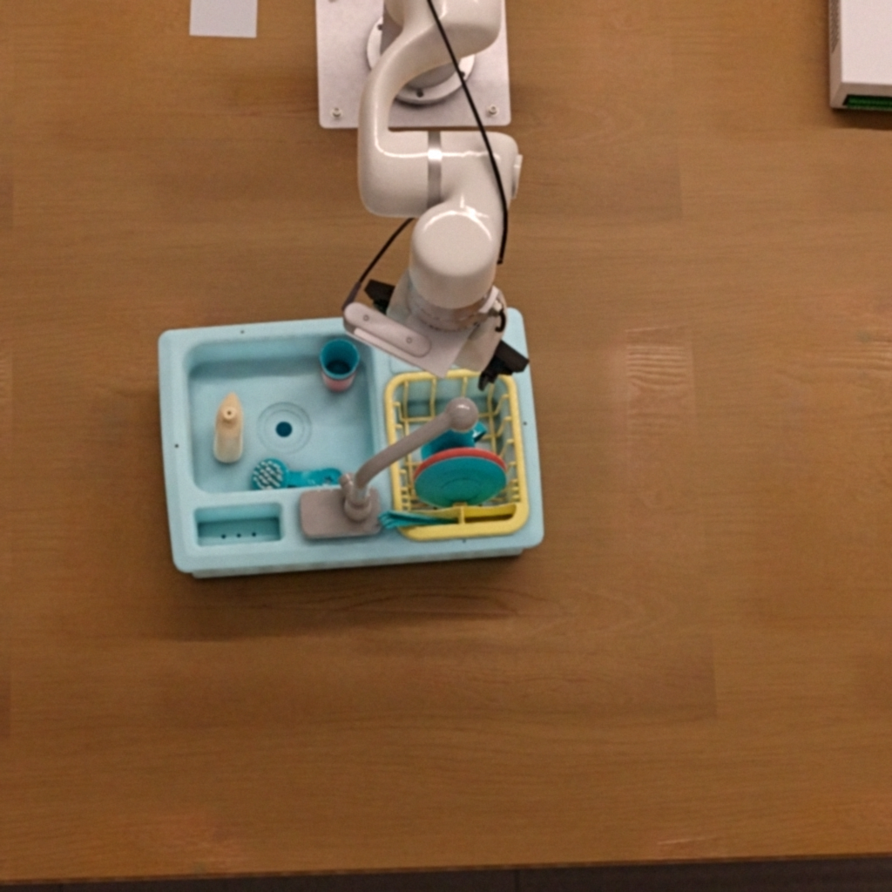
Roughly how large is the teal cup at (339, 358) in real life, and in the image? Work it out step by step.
Actual size ~ 4.4 cm
Edges: (339, 339), (339, 379)
Apparent size = 379 - 339 = 40 px
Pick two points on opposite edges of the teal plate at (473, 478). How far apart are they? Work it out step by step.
Actual size ~ 9.9 cm
Edges: (413, 485), (506, 478)
Apparent size = sqrt((506 - 413)**2 + (485 - 478)**2) = 93 px
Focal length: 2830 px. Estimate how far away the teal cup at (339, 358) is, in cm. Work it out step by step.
Depth = focal length * actual size / apparent size = 2830 * 4.4 / 40 = 311.3 cm
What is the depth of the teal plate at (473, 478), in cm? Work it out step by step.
Depth = focal length * actual size / apparent size = 2830 * 9.9 / 93 = 301.3 cm
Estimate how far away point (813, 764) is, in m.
3.058
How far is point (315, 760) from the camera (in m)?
3.028
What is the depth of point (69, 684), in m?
3.037
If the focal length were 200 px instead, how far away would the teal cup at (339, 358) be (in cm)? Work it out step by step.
Depth = focal length * actual size / apparent size = 200 * 4.4 / 40 = 22.0 cm
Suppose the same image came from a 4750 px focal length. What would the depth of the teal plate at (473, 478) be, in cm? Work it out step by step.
Depth = focal length * actual size / apparent size = 4750 * 9.9 / 93 = 505.6 cm
